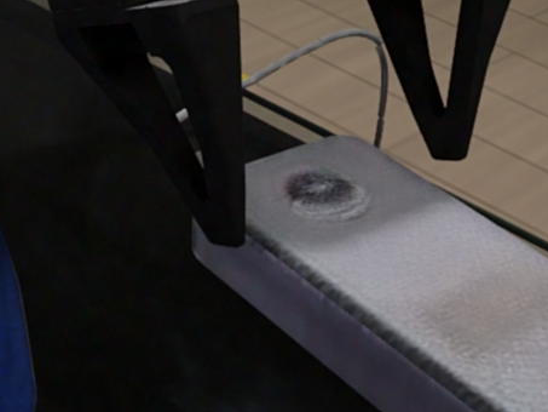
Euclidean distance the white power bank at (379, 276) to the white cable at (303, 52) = 19 centimetres.
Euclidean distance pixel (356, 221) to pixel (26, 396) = 12 centimetres.
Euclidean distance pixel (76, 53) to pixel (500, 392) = 15 centimetres.
